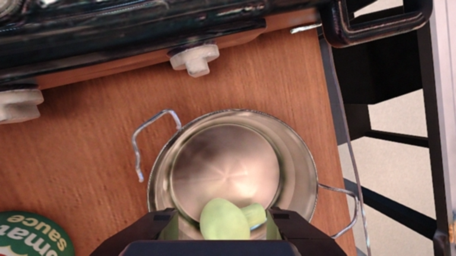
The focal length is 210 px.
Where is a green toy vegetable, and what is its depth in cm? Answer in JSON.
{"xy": [223, 221], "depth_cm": 12.2}
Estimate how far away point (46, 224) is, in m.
0.124
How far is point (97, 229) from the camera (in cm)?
13.6
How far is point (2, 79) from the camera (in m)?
0.086
